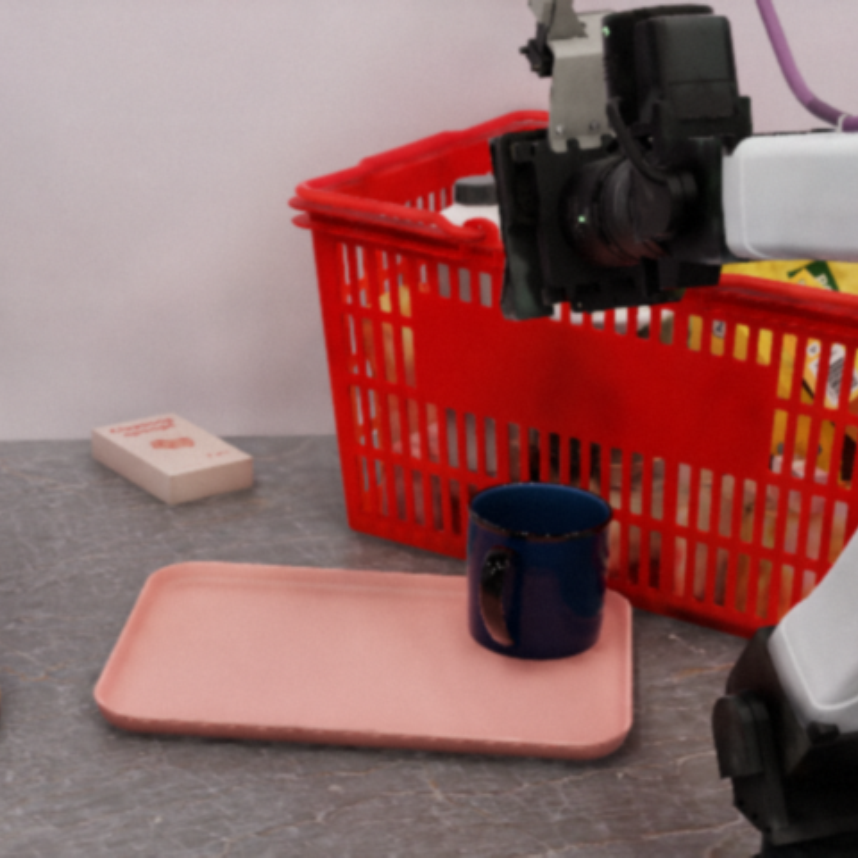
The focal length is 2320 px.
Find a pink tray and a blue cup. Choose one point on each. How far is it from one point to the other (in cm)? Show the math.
Pink tray: pixel (331, 647), depth ≈ 140.9 cm
Blue cup: pixel (528, 614), depth ≈ 138.5 cm
Difference across the image ≈ 12.1 cm
Depth difference = 140.9 - 138.5 = 2.4 cm
Straight-line distance = √(difference across the image² + depth difference²) = √(12.1² + 2.4²) = 12.3 cm
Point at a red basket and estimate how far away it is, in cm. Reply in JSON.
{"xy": [487, 351], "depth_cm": 147.4}
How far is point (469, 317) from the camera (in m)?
1.471
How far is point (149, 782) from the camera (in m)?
1.255
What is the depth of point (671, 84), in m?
1.110
